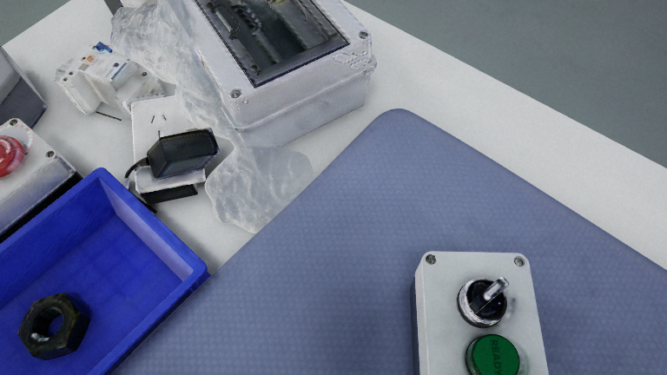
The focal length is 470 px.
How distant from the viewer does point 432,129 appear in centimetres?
44.3

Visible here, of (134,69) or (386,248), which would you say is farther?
(134,69)

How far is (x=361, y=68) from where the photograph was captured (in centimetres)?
44.7

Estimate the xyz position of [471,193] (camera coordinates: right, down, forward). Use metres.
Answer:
(0.120, 0.005, 0.408)

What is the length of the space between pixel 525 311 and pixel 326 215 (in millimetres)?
176

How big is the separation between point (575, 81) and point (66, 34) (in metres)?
1.384

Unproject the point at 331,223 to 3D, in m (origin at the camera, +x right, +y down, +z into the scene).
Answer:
(-0.002, 0.031, 0.398)

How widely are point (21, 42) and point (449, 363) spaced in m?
0.614

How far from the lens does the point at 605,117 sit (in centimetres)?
136.9

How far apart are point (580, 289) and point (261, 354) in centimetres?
25.0

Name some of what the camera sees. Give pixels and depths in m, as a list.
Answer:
- clear plastic bag [267,187]: 0.437 m
- black hex nut [76,315]: 0.386 m
- black power adapter [171,161]: 0.411 m

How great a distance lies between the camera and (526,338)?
11.14 inches

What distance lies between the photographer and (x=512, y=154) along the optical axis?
0.475 m

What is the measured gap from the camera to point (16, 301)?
0.414 meters

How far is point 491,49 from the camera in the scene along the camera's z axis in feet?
4.965

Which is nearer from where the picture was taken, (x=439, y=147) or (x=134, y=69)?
(x=439, y=147)

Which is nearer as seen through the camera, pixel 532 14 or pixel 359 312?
pixel 359 312

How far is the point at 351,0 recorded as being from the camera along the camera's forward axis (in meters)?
1.650
